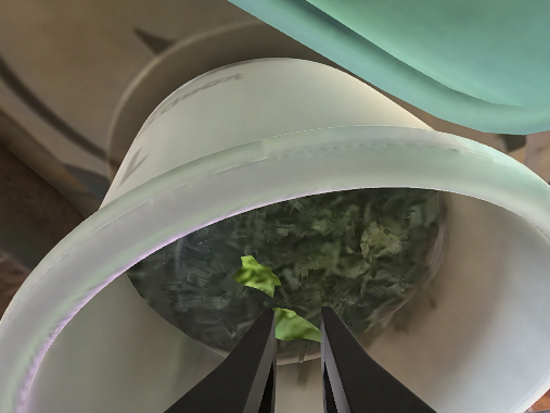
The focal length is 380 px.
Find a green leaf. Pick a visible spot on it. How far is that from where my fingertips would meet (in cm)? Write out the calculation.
Where the fingertips would meet: pixel (298, 323), depth ≈ 11.3 cm
Green leaf: pixel (289, 317), depth ≈ 10.8 cm
Forward = object depth − fingertip depth = 10.8 − 11.3 = -0.5 cm
Right of the fingertips ≈ -0.2 cm
Down from the fingertips ≈ -0.3 cm
Distance = √(forward² + right² + down²) = √((-0.5)² + (-0.2)² + (-0.3)²) = 0.6 cm
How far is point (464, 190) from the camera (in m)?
0.07
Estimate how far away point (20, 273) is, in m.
0.13
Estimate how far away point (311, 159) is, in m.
0.06
